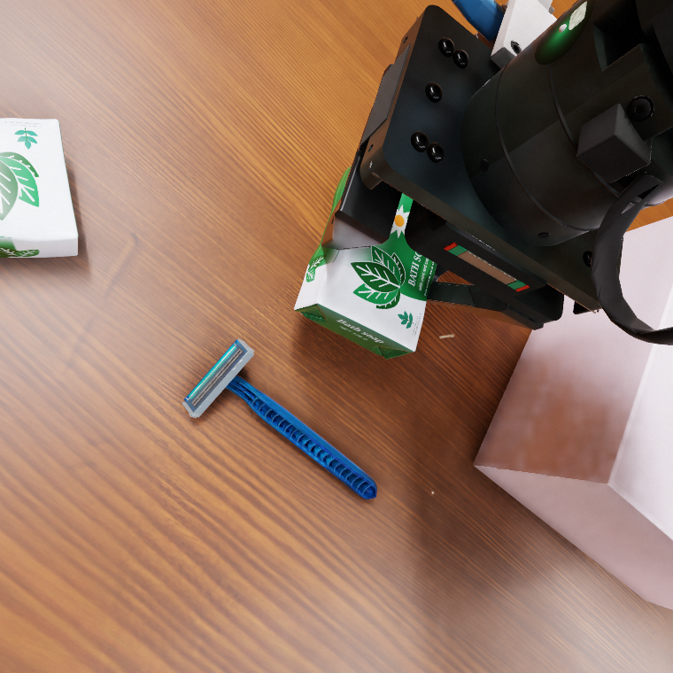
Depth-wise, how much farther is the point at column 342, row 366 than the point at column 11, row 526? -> The offset in depth of the point at column 342, row 366 relative to the point at column 11, row 526 is 7.6 cm.
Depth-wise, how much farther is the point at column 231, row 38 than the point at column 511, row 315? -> The offset in depth of the point at column 231, row 38 relative to the point at column 511, row 315 is 9.0 cm.
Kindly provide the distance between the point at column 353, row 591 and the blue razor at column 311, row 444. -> The estimated distance from the blue razor at column 311, row 444 to the point at column 353, row 591 is 8.4 cm.
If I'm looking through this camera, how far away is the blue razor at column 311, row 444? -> The camera is separated from the blue razor at column 311, row 444 by 25.5 cm.
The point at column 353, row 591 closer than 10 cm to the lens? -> No
